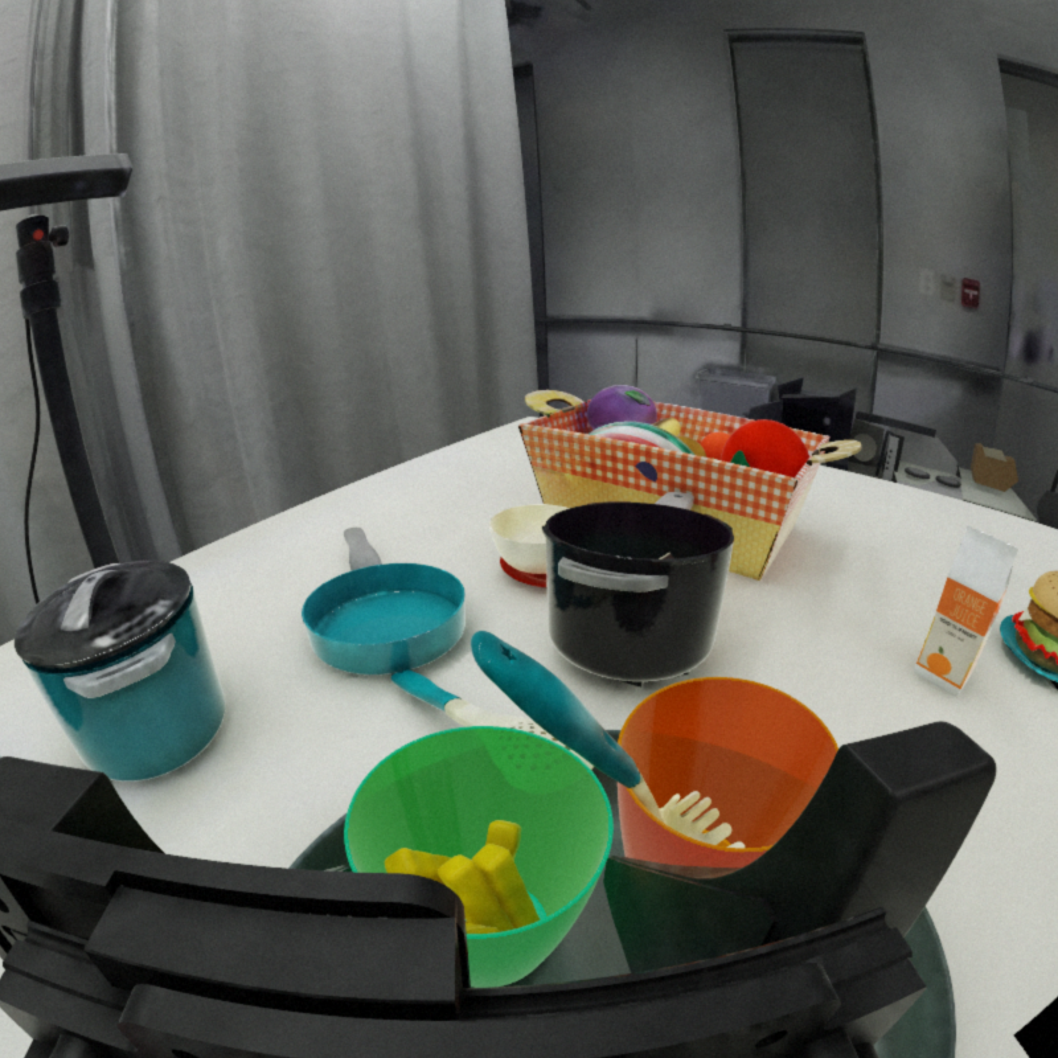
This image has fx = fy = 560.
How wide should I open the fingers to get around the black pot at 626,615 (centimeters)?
10.4 centimeters
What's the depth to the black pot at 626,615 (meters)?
0.291 meters
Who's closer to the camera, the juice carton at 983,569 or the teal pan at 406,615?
The juice carton
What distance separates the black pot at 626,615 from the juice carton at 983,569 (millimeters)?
238 millimeters
